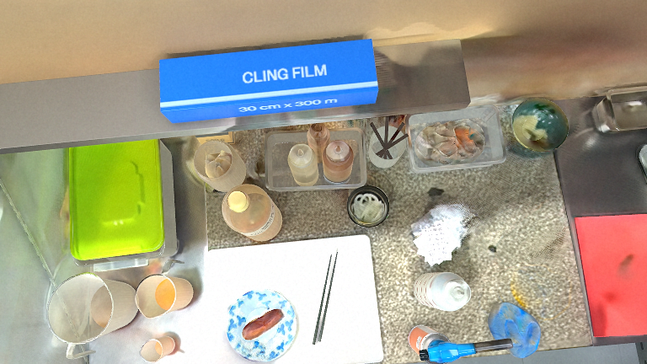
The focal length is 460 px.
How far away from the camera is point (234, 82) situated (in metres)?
0.766

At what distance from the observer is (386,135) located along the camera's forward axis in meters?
1.110

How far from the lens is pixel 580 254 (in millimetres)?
1122

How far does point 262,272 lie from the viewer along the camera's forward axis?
3.653 ft

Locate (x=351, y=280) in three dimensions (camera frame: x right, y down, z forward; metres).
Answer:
(0.068, 0.236, 1.105)

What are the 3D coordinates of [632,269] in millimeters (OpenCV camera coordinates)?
(744, 210, 1108)

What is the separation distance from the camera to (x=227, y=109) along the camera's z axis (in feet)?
2.539

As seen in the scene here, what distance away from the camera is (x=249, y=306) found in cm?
109.0

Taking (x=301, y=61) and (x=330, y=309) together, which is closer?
(x=301, y=61)

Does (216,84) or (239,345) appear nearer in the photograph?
(216,84)

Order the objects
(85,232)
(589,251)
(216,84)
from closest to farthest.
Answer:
1. (216,84)
2. (85,232)
3. (589,251)

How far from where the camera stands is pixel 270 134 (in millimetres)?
1136

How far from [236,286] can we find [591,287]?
2.797ft

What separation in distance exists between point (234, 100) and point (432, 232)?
0.539 metres

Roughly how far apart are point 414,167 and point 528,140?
0.321m

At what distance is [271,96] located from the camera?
76.0cm

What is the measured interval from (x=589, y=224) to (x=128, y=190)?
111.1 centimetres
